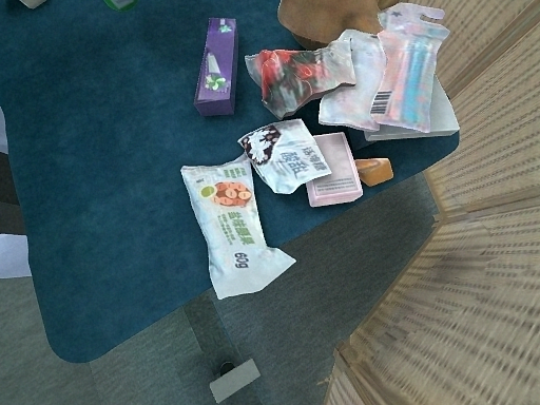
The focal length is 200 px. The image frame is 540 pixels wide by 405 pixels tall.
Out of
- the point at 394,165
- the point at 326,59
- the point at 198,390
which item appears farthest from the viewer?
the point at 198,390

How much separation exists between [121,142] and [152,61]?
0.18 m

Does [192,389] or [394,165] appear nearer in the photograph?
[394,165]

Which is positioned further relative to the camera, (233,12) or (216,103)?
(233,12)

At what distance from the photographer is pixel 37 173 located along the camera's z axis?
326 millimetres

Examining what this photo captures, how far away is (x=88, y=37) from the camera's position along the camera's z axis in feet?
1.33

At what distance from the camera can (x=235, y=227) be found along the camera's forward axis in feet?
0.91

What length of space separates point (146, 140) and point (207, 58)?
0.18 m

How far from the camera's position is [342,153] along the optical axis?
0.28m

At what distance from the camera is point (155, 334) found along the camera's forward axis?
3.049 ft

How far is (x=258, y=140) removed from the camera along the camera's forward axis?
296mm

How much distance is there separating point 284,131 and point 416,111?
0.532 feet

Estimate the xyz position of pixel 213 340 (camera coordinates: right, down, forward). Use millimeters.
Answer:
(-264, 644, 919)

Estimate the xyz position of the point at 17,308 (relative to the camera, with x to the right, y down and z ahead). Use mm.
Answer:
(-1252, 525, 973)

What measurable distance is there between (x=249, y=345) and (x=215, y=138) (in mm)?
962

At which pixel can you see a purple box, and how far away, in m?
[211, 76], 0.328 m

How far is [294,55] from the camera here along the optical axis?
0.863 feet

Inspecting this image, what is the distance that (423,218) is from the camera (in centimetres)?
104.5
